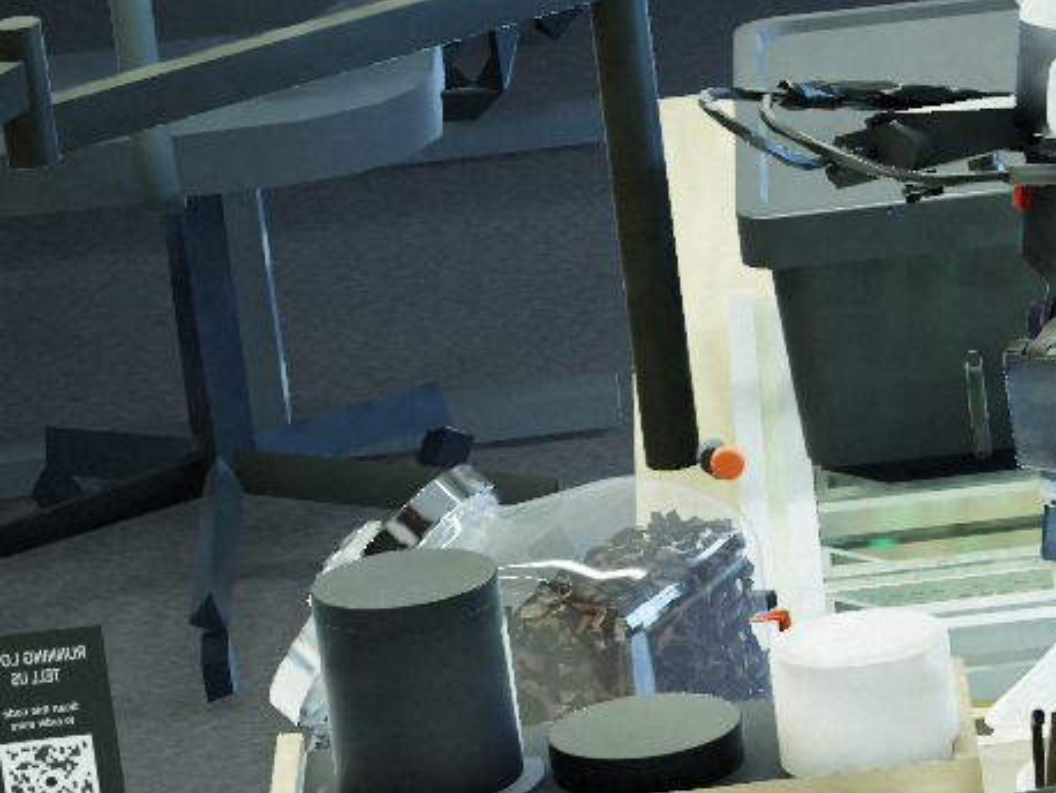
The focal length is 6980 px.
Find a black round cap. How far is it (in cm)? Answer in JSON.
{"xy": [699, 750], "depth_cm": 251.5}
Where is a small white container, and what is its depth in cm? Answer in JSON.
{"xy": [835, 674], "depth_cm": 249.2}
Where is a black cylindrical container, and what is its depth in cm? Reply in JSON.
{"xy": [404, 699], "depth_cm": 250.1}
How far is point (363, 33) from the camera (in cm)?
373.0
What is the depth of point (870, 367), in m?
3.745
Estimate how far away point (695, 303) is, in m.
4.203
